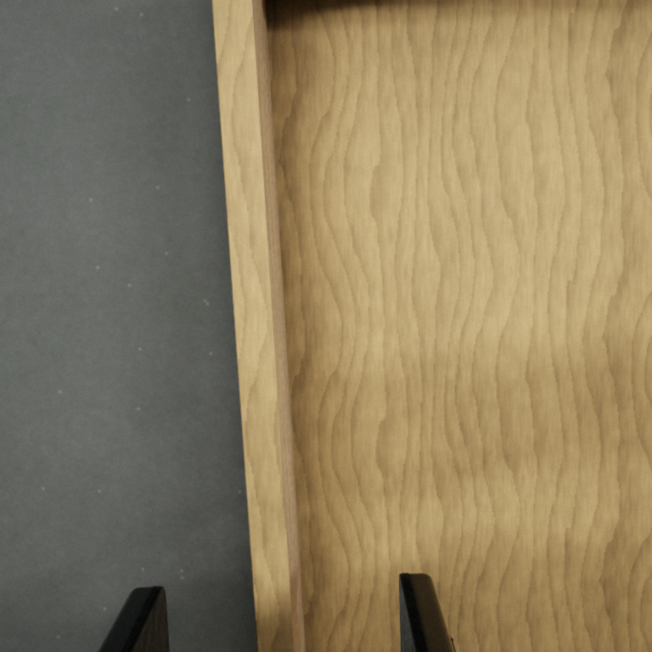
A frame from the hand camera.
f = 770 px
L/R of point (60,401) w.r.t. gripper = left
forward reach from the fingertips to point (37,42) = 5.2cm
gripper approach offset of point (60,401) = 5.2cm
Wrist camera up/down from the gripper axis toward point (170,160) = up
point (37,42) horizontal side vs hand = left
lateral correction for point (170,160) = left
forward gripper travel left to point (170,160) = 5.2cm
